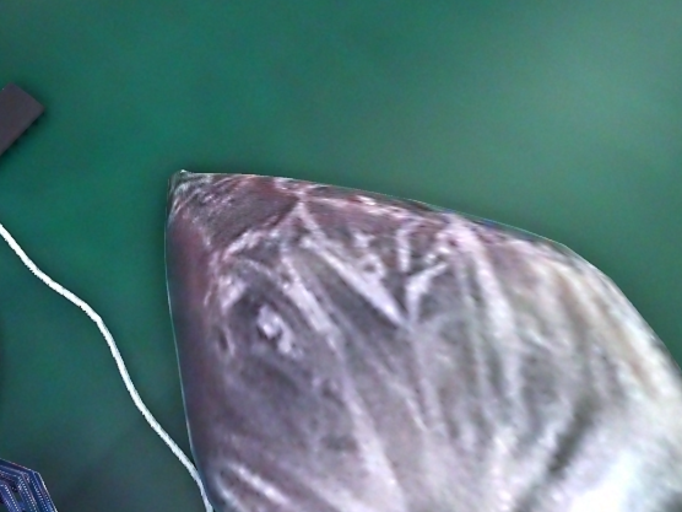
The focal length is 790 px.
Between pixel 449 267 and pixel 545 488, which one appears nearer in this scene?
pixel 545 488

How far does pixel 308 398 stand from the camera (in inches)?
12.56

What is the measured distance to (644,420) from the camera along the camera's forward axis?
1.013ft

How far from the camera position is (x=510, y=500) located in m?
0.292

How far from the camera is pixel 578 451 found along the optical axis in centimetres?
29.9

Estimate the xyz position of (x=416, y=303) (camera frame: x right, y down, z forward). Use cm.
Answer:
(3.1, 1.9, 32.2)

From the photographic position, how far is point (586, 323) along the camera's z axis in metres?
0.323

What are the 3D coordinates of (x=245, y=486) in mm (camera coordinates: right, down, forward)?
(-38, 93, 326)

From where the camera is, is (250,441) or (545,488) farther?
(250,441)

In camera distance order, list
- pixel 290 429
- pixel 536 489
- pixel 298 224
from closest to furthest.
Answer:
pixel 536 489 < pixel 290 429 < pixel 298 224

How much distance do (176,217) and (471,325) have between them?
0.164m

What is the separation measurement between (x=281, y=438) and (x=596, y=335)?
5.27 inches

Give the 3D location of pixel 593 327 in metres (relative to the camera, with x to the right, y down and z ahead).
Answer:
(0.103, 0.029, 0.323)

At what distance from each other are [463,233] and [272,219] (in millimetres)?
86

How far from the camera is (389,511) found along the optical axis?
30.1cm

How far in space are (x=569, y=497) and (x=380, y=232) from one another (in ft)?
0.430

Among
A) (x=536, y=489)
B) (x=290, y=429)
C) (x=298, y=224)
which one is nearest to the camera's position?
(x=536, y=489)

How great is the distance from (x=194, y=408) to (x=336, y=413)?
0.071 m

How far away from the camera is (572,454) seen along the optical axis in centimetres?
29.8

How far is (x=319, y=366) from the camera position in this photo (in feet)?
1.053

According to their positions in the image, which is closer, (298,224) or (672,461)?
(672,461)

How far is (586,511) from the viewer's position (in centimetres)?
29.1

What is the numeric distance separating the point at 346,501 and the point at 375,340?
2.44 inches
